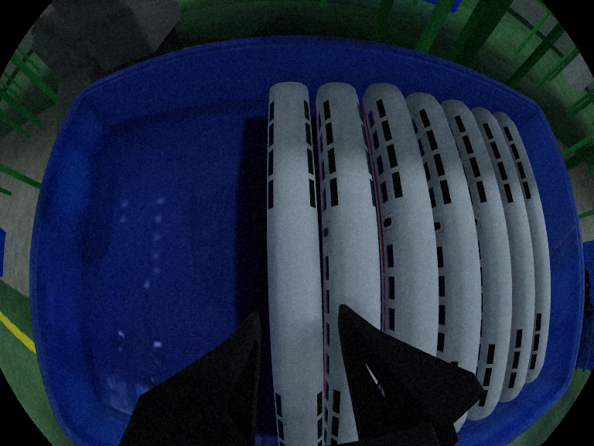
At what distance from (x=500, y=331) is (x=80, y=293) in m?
0.376

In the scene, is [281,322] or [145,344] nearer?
[281,322]

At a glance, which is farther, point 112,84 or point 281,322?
point 112,84

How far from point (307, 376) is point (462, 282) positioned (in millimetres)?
118

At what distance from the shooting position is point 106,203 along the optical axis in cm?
16.9

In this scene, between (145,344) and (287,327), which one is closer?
(287,327)

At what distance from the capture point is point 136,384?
133 mm

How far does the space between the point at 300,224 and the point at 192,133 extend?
0.461 ft

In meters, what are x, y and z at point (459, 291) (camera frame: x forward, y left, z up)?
(0.123, -0.112, -0.047)

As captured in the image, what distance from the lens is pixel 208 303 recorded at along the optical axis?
153mm

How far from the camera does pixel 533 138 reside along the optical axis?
16.4cm

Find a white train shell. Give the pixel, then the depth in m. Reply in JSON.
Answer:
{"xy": [295, 341], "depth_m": 0.114}

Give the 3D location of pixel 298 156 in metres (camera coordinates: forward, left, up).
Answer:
(0.138, -0.001, 0.042)

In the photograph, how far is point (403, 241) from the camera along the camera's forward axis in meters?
0.133

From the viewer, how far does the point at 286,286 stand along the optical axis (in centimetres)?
12.1

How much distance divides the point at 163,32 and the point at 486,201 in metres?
0.586

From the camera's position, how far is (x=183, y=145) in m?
0.181

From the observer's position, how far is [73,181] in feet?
0.473
